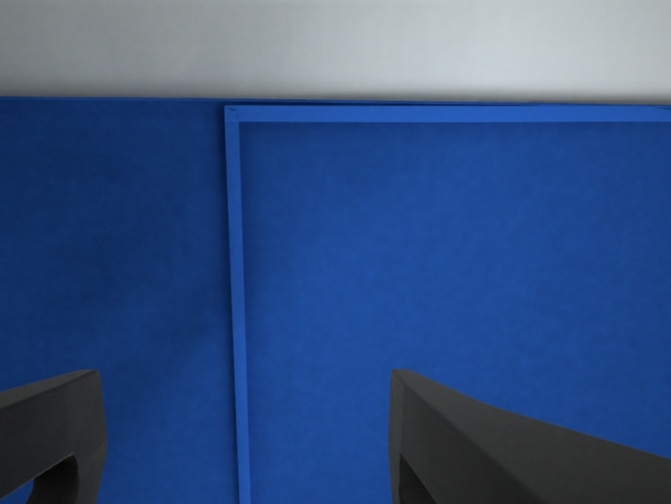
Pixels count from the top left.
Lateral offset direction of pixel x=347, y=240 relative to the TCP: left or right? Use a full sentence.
To reach pixel x=347, y=240, the hand has to go right.

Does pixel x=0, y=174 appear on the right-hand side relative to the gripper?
no

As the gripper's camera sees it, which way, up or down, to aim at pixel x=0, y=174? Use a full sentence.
In image space, the end effector points at pixel x=0, y=174 after moving up.

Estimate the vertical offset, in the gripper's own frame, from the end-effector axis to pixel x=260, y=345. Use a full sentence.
The gripper's vertical error to pixel x=260, y=345, expressed in its own frame, is 2.0 cm down.

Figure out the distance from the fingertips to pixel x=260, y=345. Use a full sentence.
The separation between the fingertips and pixel x=260, y=345 measures 6.3 cm.

